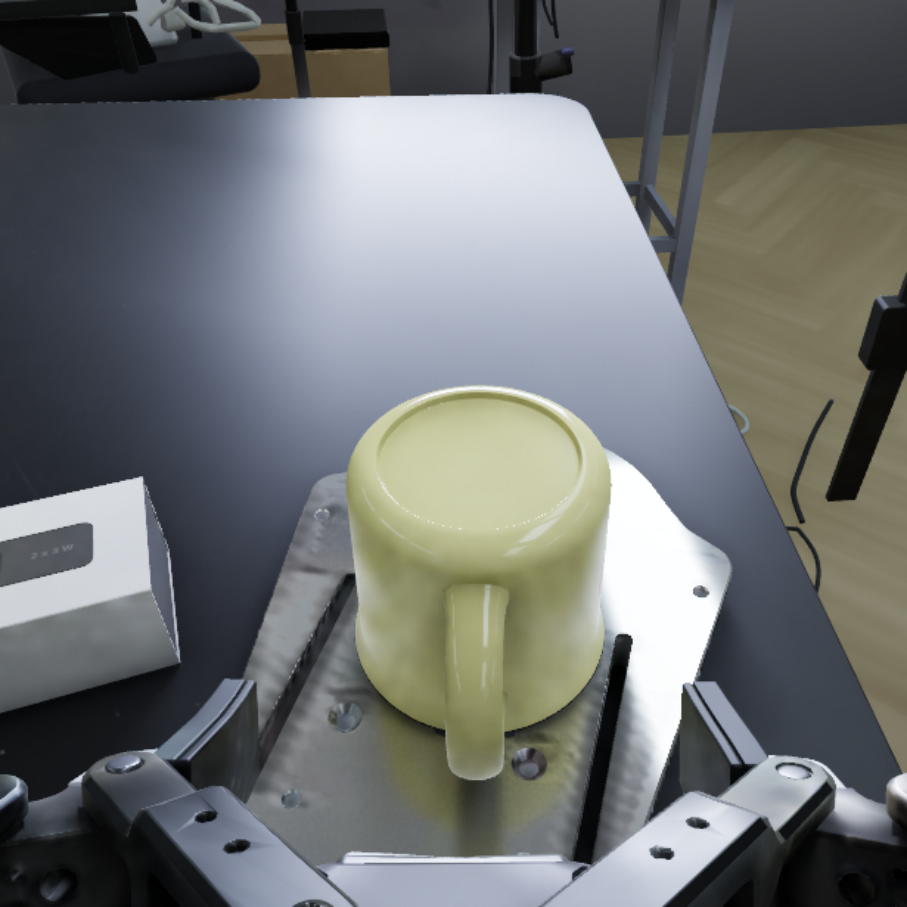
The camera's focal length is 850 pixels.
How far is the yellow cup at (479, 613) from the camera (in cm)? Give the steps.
Physical size ≈ 12.8 cm
Opposite edges: (479, 384), (479, 779)
Size in the image = 779 − 384 = 395 px
Depth = focal length × physical size ÷ size in the image = 850 × 12.8 ÷ 395 = 27.5 cm
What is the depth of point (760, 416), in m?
1.64
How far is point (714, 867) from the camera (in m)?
0.10
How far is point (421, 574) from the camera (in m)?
0.25
